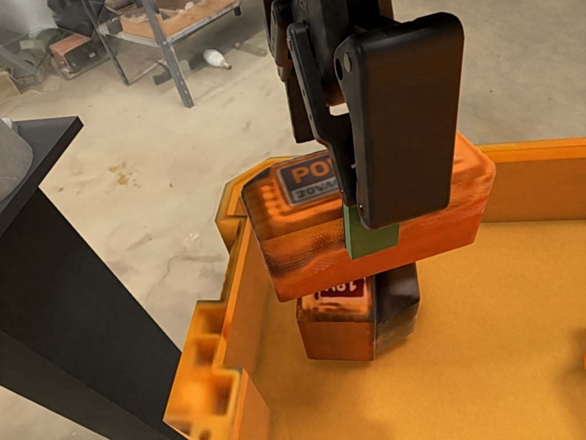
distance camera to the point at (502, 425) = 0.233 m
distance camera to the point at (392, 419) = 0.244 m
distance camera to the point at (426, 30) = 0.090 m
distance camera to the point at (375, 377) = 0.263 m
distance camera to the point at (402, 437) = 0.237 m
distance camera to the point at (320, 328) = 0.231 m
